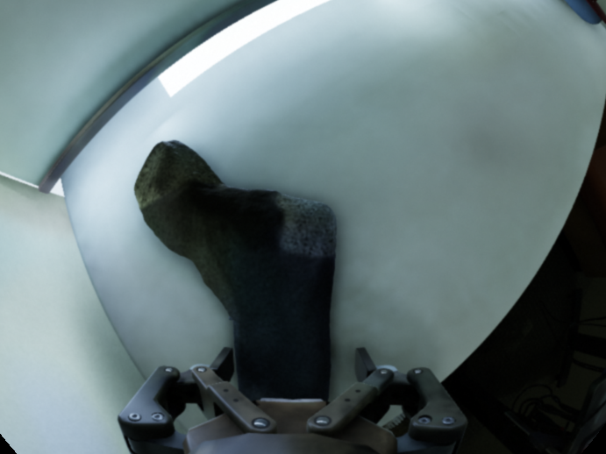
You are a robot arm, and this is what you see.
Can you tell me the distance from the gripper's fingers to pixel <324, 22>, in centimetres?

32.5 centimetres.

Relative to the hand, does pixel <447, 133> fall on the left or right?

Right.

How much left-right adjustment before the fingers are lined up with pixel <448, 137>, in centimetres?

13.6 centimetres right.

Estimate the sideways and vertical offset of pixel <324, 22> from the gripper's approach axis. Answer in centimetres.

3.2 centimetres right and 32.2 centimetres up.

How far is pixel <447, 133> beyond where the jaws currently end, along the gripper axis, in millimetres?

6 millimetres.

